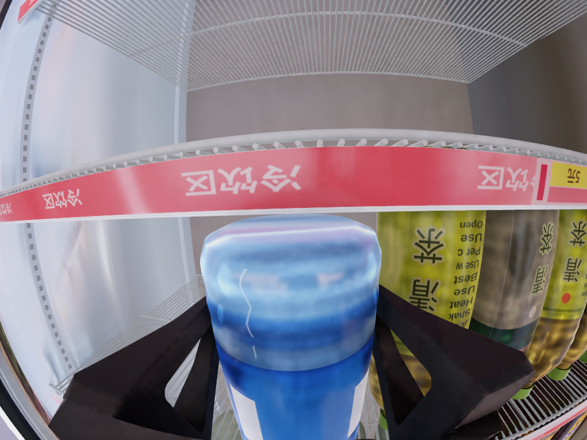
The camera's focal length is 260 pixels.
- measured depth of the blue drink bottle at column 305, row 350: 70 millimeters
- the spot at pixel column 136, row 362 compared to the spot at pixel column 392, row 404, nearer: The spot at pixel column 136, row 362
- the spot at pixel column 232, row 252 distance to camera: 72 millimeters
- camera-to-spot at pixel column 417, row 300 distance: 116 millimeters
